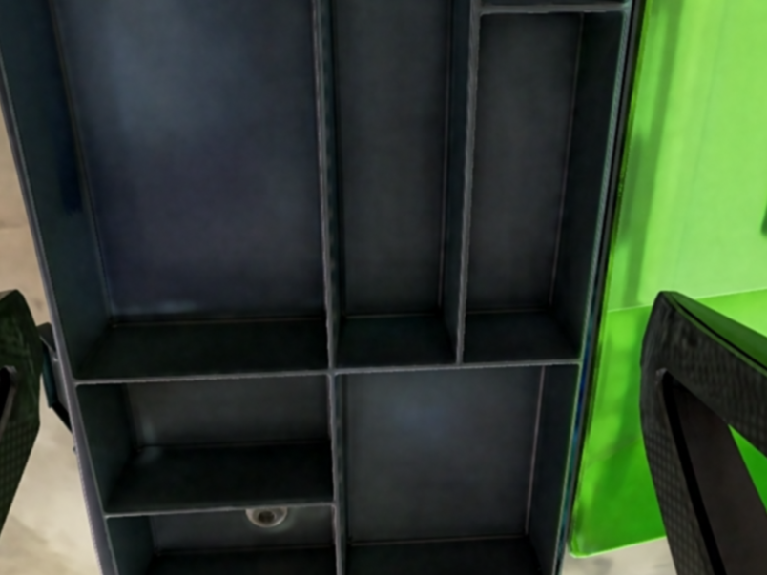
(1) How much approach distance remains between the fingertips and the spot at (355, 43)?
Solution: 149 mm
(2) Is the spot at (720, 37) still farther away than 300 mm along the line the tool tip is pointing?
Solution: nope
(3) Report the distance the spot at (94, 424) lies ahead of the fingertips along the gripper's heading.
Solution: 90 mm
(4) Relative to my gripper, is the spot at (94, 424) on the left or the right?
Solution: left
